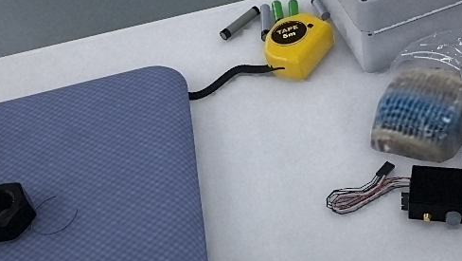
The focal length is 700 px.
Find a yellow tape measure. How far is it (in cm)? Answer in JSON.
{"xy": [312, 41], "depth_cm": 66.4}
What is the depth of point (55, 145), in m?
0.628
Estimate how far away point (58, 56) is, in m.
0.770
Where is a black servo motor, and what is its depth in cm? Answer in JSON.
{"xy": [439, 194], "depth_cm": 52.2}
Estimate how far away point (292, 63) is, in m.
0.655
